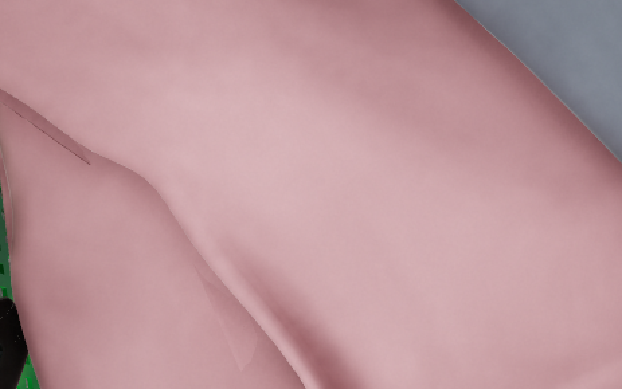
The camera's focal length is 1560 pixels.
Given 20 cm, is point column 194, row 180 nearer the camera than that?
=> no
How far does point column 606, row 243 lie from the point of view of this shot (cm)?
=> 38.8 cm
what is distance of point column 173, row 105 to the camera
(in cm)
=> 39.6 cm
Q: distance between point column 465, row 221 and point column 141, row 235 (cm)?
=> 8.6 cm
